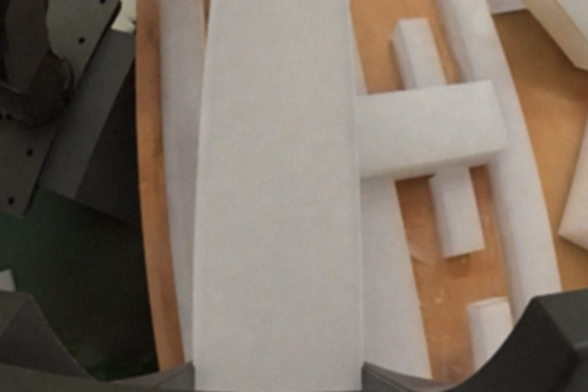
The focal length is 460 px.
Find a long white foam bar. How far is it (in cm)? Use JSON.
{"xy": [302, 177], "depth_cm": 14.0}
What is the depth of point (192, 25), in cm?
32.8
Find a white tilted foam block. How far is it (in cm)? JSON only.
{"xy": [585, 16], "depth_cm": 29.3}
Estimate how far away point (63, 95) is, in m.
0.323
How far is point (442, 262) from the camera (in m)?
0.305
